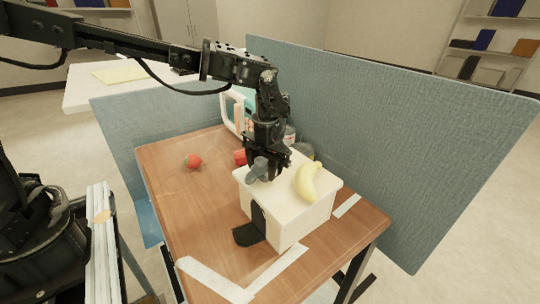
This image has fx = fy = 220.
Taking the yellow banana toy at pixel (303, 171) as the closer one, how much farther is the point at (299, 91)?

202 millimetres.

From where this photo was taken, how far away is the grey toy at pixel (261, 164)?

362 millimetres.

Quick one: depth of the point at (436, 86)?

322 millimetres.

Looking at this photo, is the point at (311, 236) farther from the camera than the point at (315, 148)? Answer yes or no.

No.

